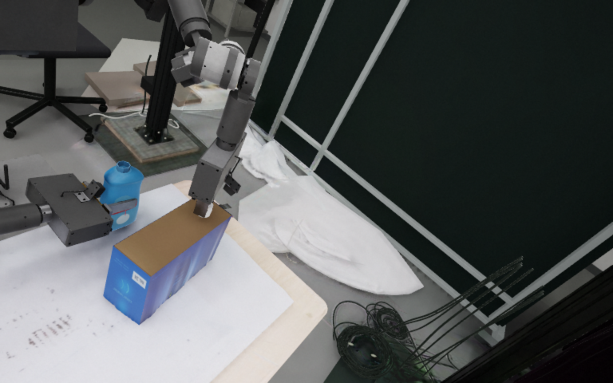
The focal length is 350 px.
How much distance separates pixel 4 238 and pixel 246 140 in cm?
168.9

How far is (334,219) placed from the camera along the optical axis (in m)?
2.19

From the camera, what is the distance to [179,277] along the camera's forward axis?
749 mm

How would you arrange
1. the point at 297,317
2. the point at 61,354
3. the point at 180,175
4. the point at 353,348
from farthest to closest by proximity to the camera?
the point at 180,175 → the point at 353,348 → the point at 297,317 → the point at 61,354

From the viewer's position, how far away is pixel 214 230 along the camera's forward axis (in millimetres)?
768

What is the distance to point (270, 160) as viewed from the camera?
8.045ft

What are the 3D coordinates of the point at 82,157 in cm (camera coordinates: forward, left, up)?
(186.2, 118.3, 17.9)

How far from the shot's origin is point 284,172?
2.44m

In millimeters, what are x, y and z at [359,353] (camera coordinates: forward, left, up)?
(1675, -252, -768)

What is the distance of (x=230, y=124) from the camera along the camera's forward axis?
0.61 metres

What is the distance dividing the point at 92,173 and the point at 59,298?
4.329 feet

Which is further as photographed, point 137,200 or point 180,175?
point 180,175

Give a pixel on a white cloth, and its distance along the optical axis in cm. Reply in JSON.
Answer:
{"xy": [309, 239], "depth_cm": 200.4}

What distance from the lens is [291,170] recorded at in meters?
2.60

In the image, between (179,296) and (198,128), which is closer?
(179,296)

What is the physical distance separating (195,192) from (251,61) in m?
0.25

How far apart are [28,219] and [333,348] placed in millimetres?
1366

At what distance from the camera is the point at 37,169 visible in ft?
4.25
